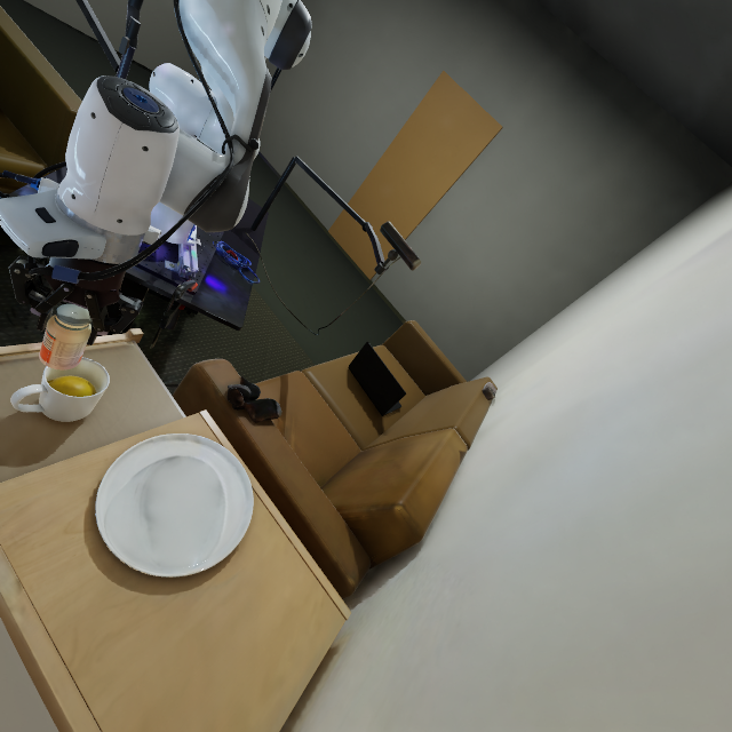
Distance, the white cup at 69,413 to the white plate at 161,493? Roughly 0.216 m
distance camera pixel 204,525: Roughly 0.624 m
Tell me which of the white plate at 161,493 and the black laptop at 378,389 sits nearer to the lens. The white plate
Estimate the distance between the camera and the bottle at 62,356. Roughly 0.506 m
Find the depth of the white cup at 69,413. Roughly 0.603 m
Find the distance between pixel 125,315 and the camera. Roughly 0.488 m
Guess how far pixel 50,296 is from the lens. Roughly 0.443 m
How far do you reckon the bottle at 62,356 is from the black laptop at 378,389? Roughly 1.325 m
